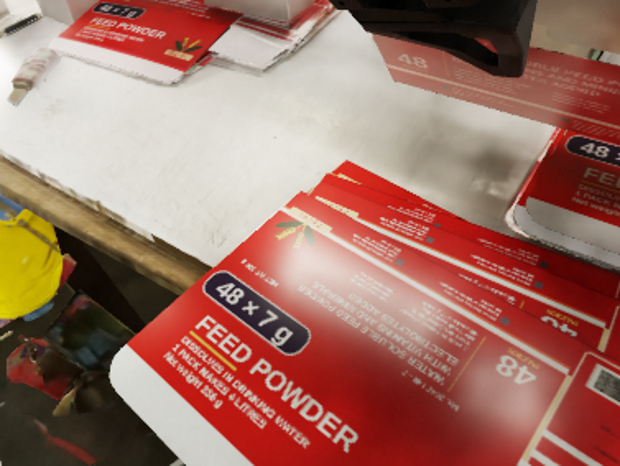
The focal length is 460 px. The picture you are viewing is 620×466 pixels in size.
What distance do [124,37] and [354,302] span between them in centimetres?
47.2

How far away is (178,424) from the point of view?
0.26 meters

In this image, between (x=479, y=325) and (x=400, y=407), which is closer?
(x=400, y=407)

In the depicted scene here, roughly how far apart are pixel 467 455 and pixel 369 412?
0.06m

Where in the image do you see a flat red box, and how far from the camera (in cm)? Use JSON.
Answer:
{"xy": [127, 22], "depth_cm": 59.4}

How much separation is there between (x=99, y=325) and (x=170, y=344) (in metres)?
0.42

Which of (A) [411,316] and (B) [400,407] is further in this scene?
(A) [411,316]

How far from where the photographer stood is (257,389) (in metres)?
0.27

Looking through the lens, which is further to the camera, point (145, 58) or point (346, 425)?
point (145, 58)

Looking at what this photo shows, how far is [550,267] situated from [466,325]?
0.08 metres

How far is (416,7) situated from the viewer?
173mm

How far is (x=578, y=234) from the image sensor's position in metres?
0.34

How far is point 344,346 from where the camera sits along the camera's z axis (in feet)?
0.94

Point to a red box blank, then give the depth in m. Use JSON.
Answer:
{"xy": [527, 223], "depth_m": 0.349}

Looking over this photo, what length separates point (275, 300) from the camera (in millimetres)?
311

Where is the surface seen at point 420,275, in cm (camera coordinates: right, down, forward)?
(7.5, 3.0, 32.0)

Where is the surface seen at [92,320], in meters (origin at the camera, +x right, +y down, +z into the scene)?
(-0.315, 0.127, 0.645)

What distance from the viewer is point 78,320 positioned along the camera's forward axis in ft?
2.06

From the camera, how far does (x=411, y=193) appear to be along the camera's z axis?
0.38 meters
